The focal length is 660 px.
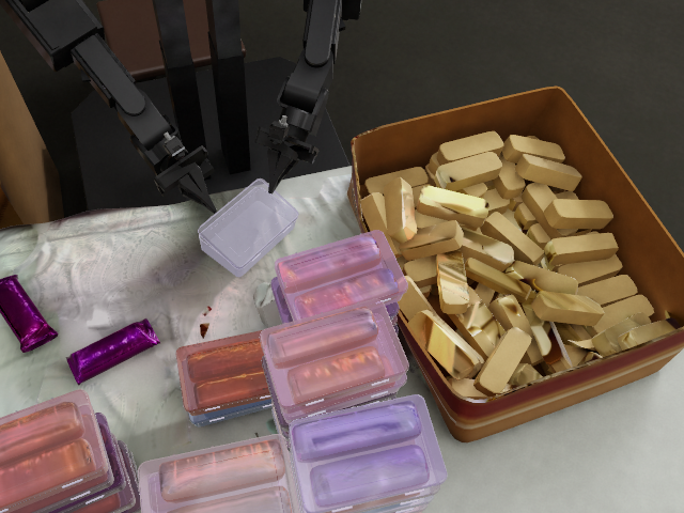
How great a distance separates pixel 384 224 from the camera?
1100 millimetres

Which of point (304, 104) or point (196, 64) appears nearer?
point (304, 104)

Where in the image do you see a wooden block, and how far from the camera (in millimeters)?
(580, 253), 1098 millimeters

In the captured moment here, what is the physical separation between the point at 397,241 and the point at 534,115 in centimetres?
38.1

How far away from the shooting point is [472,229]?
3.702 feet

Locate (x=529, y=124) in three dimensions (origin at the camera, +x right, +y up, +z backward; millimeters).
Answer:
(355, 250, -1262)

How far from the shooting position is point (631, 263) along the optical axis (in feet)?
3.697

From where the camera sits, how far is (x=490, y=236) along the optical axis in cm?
116.5

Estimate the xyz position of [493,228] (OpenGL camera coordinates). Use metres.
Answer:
(0.260, 0.049, -1.143)

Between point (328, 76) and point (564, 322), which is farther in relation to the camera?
point (328, 76)

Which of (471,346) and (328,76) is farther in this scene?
(328,76)

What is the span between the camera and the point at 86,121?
157.6 centimetres

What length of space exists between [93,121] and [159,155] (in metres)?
0.563

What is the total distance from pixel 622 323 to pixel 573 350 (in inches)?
3.29

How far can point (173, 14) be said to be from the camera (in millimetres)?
1115

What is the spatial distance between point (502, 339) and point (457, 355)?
0.076m

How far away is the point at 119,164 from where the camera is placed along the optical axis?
1.521 m

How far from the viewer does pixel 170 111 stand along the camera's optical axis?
5.289 ft
